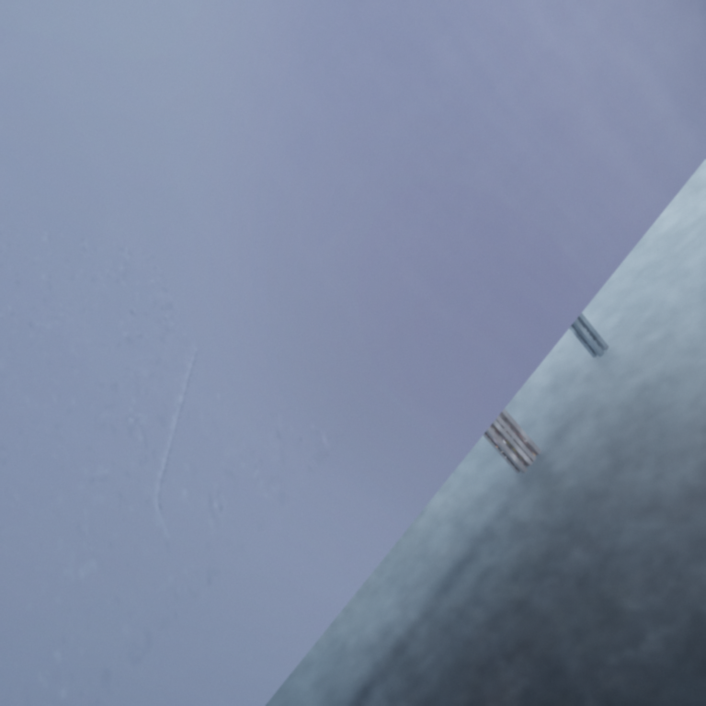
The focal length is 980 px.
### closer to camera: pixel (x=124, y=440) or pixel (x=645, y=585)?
pixel (x=124, y=440)

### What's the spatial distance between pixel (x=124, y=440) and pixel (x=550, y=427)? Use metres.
1.70 meters

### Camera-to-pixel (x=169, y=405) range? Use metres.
0.38 meters

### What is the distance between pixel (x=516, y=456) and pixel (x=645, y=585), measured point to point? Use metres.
0.53 meters

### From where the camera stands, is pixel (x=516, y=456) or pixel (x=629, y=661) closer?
pixel (x=629, y=661)

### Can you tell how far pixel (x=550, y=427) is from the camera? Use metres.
1.99 meters

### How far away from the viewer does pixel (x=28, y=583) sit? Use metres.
0.35 meters

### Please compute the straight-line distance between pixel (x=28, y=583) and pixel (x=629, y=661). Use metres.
1.12 meters

